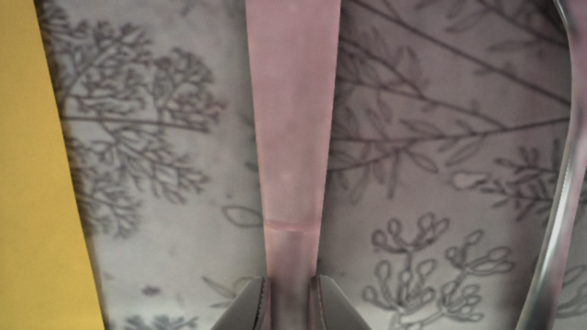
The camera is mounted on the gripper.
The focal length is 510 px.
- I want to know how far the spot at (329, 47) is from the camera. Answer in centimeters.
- 8.6 cm.
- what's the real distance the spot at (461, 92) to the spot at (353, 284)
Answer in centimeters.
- 4.7 cm.
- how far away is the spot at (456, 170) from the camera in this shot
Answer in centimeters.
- 10.4 cm.
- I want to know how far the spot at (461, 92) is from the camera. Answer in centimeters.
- 9.9 cm.
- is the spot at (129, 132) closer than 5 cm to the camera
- No.
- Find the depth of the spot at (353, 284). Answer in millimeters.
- 112 mm.
